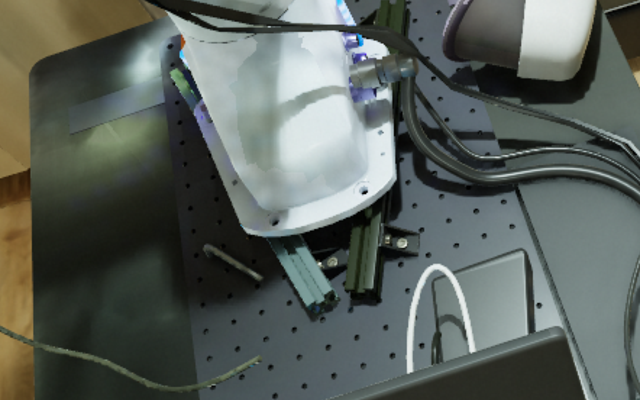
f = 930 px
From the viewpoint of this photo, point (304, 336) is eight hundred three millimetres away.
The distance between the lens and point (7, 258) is one thousand nine hundred ninety-one millimetres.
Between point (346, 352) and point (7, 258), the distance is one thousand three hundred sixty-four millimetres.
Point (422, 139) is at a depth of seven hundred eighty-four millimetres.
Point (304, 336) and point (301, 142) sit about one hundred sixty-eight millimetres from each other.
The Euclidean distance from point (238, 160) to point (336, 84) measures one hundred millimetres.
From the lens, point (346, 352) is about seven hundred eighty-three millimetres away.
